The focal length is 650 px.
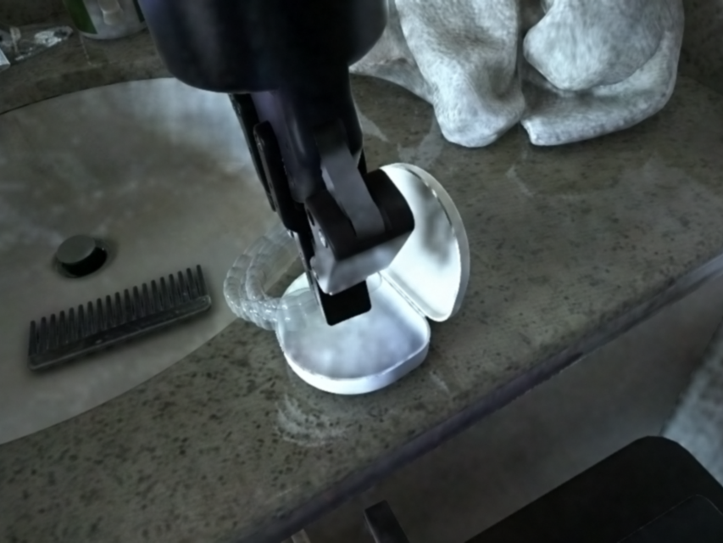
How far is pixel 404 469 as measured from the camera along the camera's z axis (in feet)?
1.320

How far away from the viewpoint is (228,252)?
1.910 feet

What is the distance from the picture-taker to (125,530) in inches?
11.28

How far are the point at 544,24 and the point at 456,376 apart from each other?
23.8 centimetres

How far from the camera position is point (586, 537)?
37.9cm

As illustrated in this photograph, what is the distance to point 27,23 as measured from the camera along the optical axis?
62.3 centimetres

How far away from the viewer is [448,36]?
0.428 metres

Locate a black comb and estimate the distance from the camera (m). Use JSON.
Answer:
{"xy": [48, 355], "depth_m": 0.518}

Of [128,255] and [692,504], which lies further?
[128,255]

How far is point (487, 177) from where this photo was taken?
422 mm

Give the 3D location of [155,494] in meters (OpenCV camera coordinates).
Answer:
(-0.094, 0.102, 0.297)

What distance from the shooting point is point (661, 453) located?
0.410 metres

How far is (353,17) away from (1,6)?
560 mm

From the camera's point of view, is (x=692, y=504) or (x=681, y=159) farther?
(x=681, y=159)

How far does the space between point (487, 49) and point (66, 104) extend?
0.376 m

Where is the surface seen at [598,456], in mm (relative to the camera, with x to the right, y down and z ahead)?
(227, 177, 629)

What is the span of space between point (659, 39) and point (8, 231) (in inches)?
22.42

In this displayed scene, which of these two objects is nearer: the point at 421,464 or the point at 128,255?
the point at 421,464
